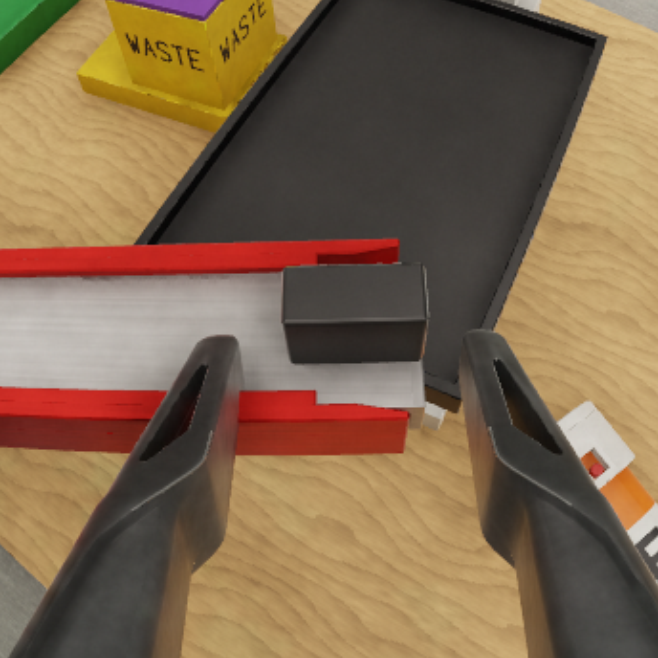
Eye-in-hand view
Question: What's the camera's distance to the surface at x=538, y=463, in mm?
Answer: 75 millimetres.

Question: Tell me the distance from the viewpoint to the surface at x=362, y=496. (Unit: mm)
Answer: 218 millimetres or so.

Question: How far is the surface at x=494, y=144 to the surface at x=345, y=572, in mm?
Answer: Around 126 millimetres.

